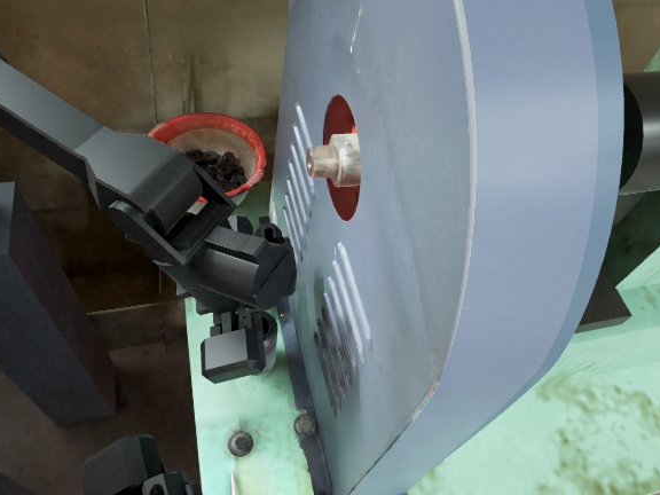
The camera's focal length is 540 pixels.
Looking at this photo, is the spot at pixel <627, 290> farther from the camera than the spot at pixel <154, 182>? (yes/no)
yes
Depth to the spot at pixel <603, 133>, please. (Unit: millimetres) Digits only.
281
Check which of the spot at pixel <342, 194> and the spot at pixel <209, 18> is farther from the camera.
spot at pixel <209, 18>
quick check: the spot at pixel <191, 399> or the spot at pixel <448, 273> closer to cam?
spot at pixel <448, 273>
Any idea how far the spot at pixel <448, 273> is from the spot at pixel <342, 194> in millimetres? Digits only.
367
